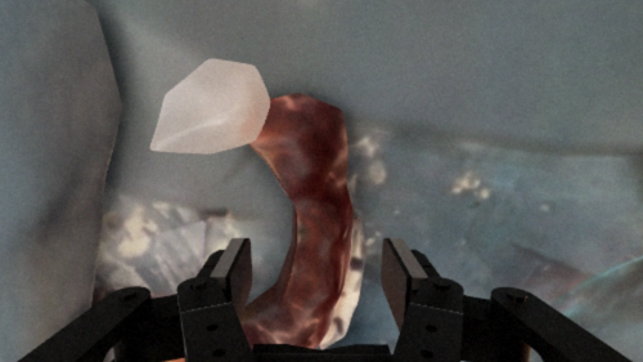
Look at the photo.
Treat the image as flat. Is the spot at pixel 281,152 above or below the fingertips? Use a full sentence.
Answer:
The spot at pixel 281,152 appears above the fingertips in the image.
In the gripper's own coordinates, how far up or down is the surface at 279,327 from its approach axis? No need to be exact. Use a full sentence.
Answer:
The up/down offset of the surface at 279,327 from the tool axis, in gripper coordinates, is 0.05 m down.
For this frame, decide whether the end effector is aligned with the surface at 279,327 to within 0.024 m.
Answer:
No
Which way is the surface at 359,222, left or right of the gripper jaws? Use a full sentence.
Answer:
In this image, the surface at 359,222 sits on the gripper's right.
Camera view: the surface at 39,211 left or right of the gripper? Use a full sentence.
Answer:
With the gripper as reference, the surface at 39,211 sits to the left.
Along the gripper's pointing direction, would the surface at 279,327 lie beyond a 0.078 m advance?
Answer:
No
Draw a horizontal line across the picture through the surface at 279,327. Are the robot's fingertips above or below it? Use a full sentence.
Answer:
In the picture, the robot's fingertips are above the surface at 279,327.
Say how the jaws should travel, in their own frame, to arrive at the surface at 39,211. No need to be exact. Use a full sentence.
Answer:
Using the gripper's own axes, the move from the fingertips to the surface at 39,211 is 0.11 m to the left, 0.02 m up and 0.01 m forward.
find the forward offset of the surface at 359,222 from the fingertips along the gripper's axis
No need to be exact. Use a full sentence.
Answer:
Projected onto the approach axis, the distance from the fingertips to the surface at 359,222 comes to 0.06 m.
